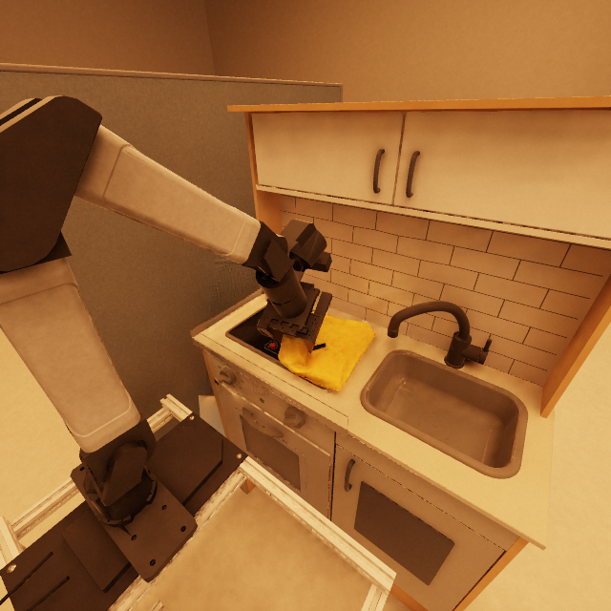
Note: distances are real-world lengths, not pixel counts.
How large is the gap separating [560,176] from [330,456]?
54.7 centimetres

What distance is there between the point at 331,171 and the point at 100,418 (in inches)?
18.75

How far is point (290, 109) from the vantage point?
0.481 meters

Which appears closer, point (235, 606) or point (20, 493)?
point (235, 606)

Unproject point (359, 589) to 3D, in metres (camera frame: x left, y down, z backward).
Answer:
(-0.148, 0.778, -0.832)

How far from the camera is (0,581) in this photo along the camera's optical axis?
86.1cm

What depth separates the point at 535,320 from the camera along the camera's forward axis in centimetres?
50.3

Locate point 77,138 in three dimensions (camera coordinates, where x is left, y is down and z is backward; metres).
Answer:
(0.150, -0.110, -0.200)

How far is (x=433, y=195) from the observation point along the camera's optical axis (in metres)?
0.442

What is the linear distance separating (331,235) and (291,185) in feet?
0.463

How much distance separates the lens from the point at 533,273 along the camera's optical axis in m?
0.475

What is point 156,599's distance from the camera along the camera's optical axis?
82.4cm

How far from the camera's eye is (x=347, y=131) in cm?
47.4

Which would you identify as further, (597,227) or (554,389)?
(554,389)

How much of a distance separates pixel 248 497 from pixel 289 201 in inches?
38.02

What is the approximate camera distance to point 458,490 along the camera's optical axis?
1.323 feet
